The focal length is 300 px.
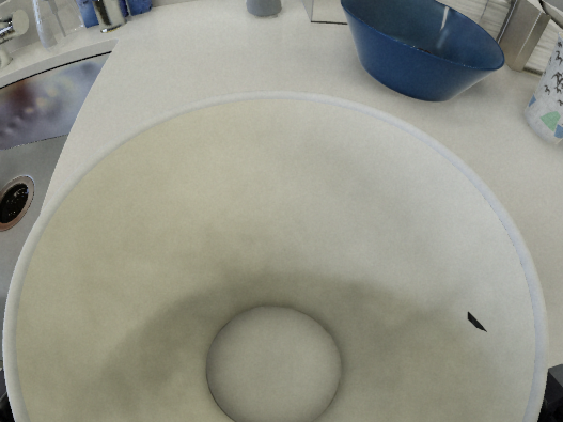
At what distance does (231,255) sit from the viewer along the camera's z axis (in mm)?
101

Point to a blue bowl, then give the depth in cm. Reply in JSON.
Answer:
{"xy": [458, 58], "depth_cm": 28.2}

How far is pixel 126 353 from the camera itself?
0.207 feet

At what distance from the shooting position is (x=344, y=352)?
12.0 centimetres

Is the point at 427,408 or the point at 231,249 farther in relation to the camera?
the point at 231,249

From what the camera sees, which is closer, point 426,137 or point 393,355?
point 426,137

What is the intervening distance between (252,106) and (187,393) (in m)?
0.094

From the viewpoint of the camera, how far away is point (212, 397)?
0.364ft

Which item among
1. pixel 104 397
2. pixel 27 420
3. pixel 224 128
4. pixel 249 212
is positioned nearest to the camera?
pixel 27 420

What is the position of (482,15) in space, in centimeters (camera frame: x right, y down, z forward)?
(29.1, -28.5, 30.9)

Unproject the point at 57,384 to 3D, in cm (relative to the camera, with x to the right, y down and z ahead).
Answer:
(-3.7, 2.8, 3.5)

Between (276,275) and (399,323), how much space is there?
52mm

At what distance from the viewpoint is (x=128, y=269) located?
0.068m

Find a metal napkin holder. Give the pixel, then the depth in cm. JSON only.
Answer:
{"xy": [515, 41], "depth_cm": 30.8}

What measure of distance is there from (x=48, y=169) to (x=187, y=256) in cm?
52.1

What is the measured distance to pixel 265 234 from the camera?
98 mm

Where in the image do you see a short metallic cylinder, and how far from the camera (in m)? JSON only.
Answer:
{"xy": [109, 10], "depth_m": 0.315}

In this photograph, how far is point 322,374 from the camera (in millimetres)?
120

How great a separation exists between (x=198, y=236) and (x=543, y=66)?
57.7 centimetres

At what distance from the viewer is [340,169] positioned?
73 mm
